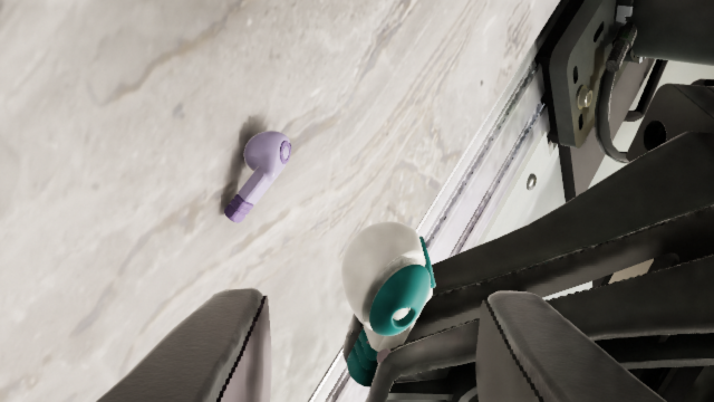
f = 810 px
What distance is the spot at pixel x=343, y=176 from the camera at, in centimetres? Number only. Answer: 30.5
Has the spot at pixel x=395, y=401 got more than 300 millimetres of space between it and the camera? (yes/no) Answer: no
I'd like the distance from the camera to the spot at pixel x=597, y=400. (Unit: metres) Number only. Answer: 0.061
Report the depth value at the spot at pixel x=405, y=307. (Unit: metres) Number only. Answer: 0.104
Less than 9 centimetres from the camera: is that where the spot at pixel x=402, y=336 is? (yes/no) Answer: no
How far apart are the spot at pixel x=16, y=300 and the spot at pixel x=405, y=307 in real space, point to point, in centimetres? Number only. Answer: 13.0
